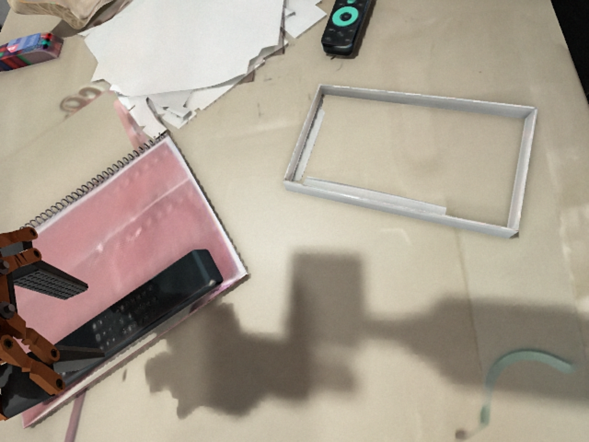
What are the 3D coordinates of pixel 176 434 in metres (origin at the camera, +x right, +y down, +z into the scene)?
(-0.113, 0.204, 0.276)

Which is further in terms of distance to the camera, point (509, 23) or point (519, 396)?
point (509, 23)

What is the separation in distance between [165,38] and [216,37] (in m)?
0.09

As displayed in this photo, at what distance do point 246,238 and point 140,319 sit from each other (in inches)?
5.28

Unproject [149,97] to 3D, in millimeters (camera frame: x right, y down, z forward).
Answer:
(-210, -179, 417)

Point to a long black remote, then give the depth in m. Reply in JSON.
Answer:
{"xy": [177, 282], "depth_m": 0.298}

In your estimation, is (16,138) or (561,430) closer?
(561,430)

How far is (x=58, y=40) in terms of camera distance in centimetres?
50.3

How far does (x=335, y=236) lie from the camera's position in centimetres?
30.0

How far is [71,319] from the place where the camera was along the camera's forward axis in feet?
1.07

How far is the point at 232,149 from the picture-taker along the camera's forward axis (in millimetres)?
362

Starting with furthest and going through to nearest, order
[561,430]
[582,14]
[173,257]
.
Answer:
[582,14] > [173,257] > [561,430]

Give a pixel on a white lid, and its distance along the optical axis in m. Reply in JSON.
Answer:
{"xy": [333, 192], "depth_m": 0.300}

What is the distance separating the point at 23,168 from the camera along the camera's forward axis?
435 mm

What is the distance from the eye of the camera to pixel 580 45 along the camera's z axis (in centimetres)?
39.1

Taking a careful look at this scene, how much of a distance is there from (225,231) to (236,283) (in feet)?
0.20

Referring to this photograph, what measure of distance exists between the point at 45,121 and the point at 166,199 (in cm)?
29.4

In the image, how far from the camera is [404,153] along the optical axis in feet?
1.02

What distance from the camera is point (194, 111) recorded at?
39.2cm

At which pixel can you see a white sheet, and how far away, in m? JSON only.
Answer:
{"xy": [209, 94], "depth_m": 0.396}
